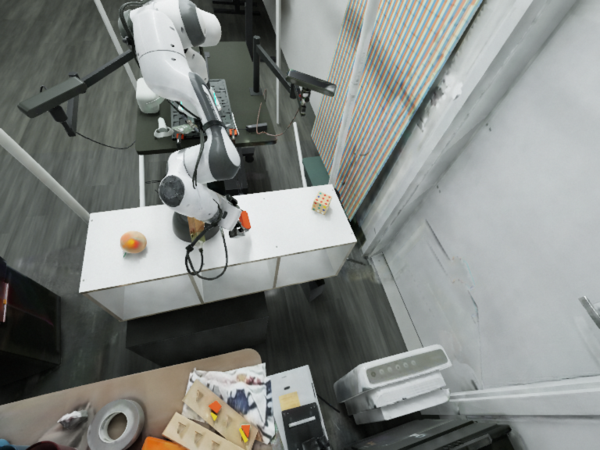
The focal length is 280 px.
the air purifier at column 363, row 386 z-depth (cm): 112.1
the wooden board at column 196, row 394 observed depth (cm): 77.7
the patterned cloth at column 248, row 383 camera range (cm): 81.8
